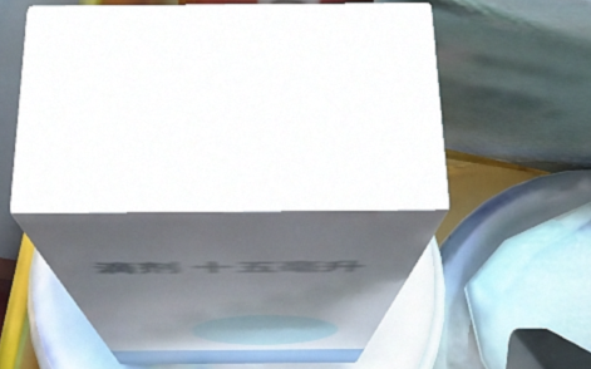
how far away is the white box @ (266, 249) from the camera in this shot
10.6 centimetres
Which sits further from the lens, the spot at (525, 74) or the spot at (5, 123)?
the spot at (5, 123)
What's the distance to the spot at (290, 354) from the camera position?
16.8 centimetres
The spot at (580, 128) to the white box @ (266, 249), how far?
12.5 centimetres
